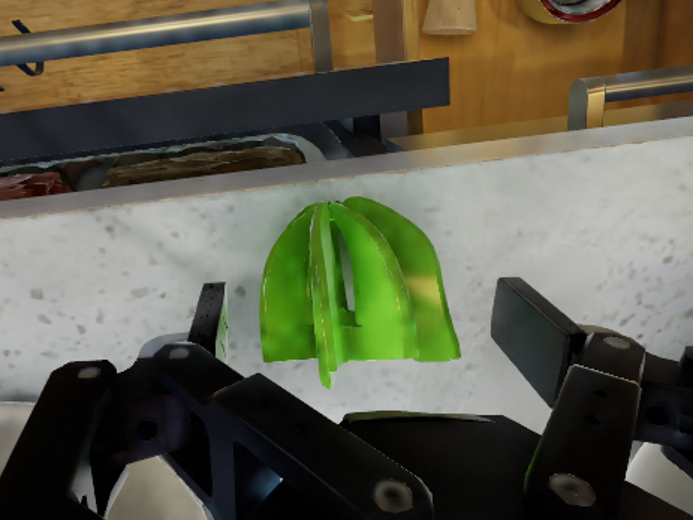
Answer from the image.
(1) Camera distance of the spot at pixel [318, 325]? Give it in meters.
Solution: 0.130
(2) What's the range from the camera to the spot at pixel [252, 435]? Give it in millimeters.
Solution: 84
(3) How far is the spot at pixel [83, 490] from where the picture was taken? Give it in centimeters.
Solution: 8.2
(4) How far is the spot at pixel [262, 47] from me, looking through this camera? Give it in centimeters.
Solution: 97.6
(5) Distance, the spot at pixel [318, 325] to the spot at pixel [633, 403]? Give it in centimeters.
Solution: 6.7
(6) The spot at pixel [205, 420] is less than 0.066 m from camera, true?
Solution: No
